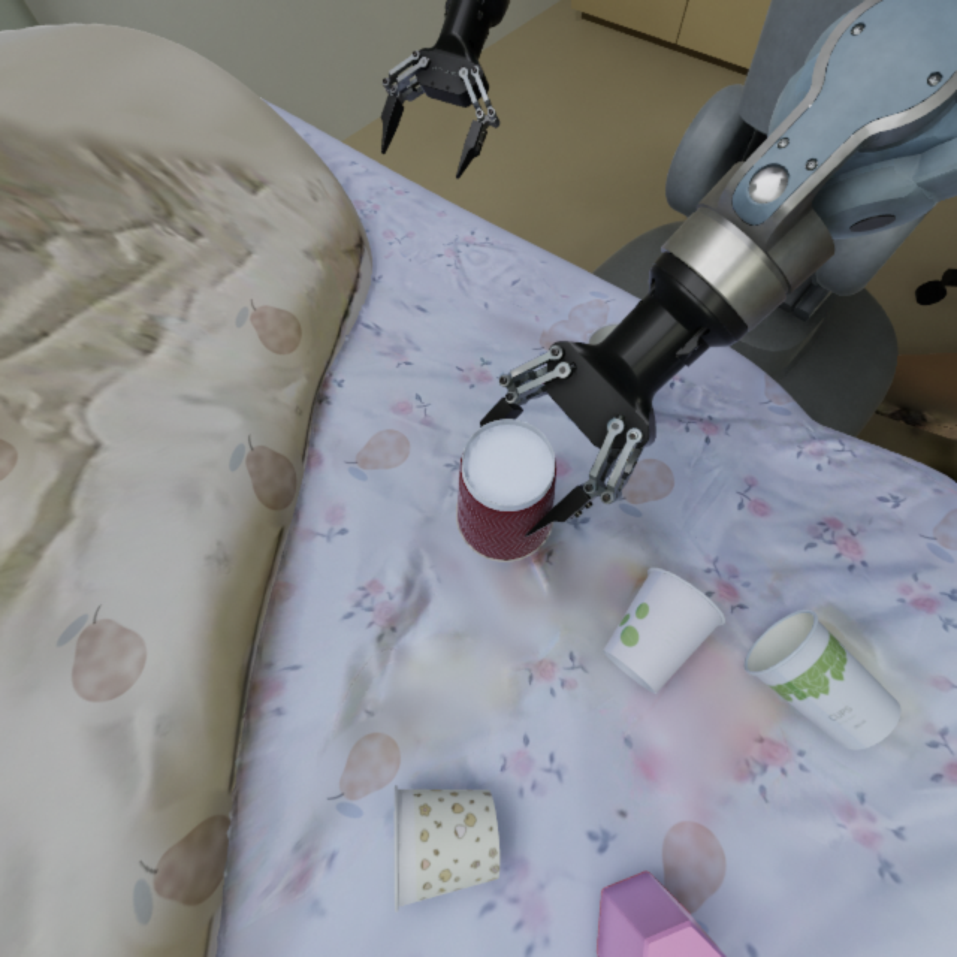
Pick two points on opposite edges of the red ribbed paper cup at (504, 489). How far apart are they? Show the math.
True size ≈ 6.6 cm
Edges: (459, 487), (554, 493)
Apparent size = √((554 - 459)² + (493 - 487)²) = 95 px
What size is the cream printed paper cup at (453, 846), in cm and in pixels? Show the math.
True size ≈ 7.0 cm
Edges: (394, 848), (499, 846)
Apparent size = √((499 - 394)² + (848 - 846)²) = 105 px
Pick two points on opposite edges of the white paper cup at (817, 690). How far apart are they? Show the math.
True size ≈ 5.8 cm
Edges: (798, 710), (852, 656)
Apparent size = √((852 - 798)² + (710 - 656)²) = 76 px
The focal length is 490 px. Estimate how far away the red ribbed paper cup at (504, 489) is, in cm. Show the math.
Distance = focal length × true size / apparent size = 490 × 6.6 / 95 = 34.0 cm
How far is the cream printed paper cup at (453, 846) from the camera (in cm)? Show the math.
Distance = focal length × true size / apparent size = 490 × 7.0 / 105 = 32.7 cm
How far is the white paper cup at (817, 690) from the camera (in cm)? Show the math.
Distance = focal length × true size / apparent size = 490 × 5.8 / 76 = 37.4 cm
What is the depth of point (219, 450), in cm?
43.9
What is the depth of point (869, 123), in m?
0.213
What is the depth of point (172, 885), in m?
0.323
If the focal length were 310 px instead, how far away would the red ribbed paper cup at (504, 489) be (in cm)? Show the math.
Distance = focal length × true size / apparent size = 310 × 6.6 / 95 = 21.5 cm
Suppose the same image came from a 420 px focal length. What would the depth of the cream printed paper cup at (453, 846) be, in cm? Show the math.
Distance = focal length × true size / apparent size = 420 × 7.0 / 105 = 28.0 cm
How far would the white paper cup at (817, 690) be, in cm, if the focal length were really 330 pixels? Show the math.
Distance = focal length × true size / apparent size = 330 × 5.8 / 76 = 25.2 cm
